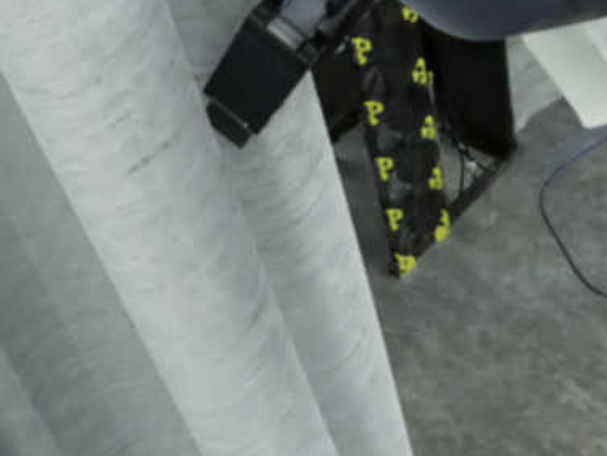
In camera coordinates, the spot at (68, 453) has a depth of 22.8 in.
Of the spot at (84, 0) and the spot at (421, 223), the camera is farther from the spot at (421, 223).
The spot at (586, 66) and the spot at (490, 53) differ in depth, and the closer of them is the spot at (586, 66).
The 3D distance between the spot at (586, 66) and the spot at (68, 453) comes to 14.2 in.
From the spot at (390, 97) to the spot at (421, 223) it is 11.4 in.
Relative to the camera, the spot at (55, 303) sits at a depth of 21.1 in.
